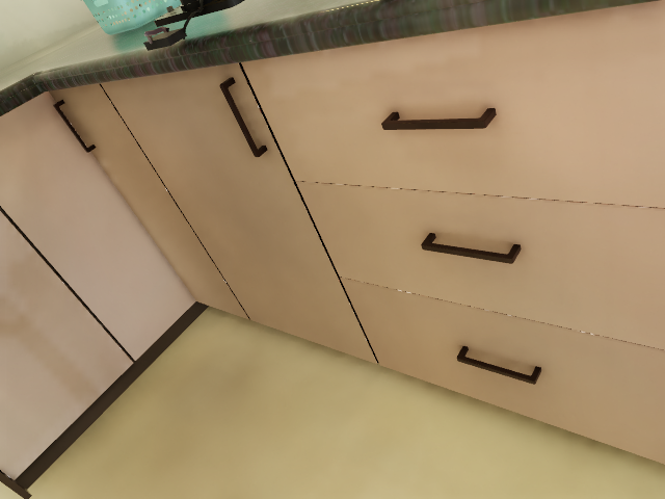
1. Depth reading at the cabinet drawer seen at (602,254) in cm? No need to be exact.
62 cm
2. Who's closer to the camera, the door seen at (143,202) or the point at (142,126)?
the point at (142,126)
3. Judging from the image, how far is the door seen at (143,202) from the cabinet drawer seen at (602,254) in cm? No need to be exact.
109 cm
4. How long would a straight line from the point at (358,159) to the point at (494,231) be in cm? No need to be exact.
22 cm
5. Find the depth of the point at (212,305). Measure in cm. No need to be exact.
156 cm
